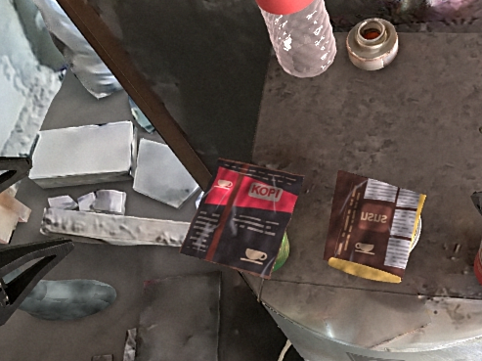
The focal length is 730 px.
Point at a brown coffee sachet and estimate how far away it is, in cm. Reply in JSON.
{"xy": [366, 218], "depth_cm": 59.9}
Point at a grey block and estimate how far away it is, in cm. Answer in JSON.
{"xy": [99, 163], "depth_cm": 216.4}
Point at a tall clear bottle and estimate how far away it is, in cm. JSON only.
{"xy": [291, 31], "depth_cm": 70.8}
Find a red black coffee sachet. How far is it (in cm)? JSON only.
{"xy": [237, 199], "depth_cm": 64.3}
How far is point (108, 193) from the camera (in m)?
2.164
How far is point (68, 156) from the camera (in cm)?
220.0
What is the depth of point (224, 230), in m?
0.632
